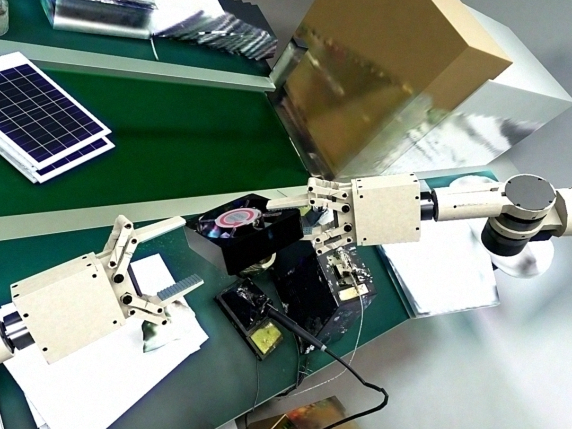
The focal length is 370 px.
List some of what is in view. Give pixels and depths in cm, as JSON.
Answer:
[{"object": "black cord", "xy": [376, 409], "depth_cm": 58.7}, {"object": "black iron stand", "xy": [248, 310], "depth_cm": 72.5}, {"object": "black fan", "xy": [242, 223], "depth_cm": 47.8}]

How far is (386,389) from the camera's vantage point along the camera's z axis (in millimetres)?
1814

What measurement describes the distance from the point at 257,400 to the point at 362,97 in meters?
1.93

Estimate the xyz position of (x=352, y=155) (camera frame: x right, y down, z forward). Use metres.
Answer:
(0.416, -0.366, 2.341)

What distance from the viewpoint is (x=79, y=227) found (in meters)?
0.69

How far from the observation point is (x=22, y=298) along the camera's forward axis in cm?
34.6

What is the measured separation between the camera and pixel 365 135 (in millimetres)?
2251

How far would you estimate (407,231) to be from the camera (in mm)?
481

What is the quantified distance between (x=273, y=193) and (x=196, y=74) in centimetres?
43.7

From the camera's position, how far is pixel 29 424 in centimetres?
51.3

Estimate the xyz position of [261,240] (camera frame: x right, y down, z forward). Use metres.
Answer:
(-0.029, 0.031, 0.455)

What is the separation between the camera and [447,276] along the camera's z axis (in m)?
1.19

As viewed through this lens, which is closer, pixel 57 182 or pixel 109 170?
pixel 57 182

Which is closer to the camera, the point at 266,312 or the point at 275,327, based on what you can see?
the point at 266,312

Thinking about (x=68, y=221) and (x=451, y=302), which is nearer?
(x=68, y=221)

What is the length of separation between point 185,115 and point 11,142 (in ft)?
1.42

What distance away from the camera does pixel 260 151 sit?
1107 millimetres

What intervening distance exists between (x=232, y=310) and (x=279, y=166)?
0.51 meters
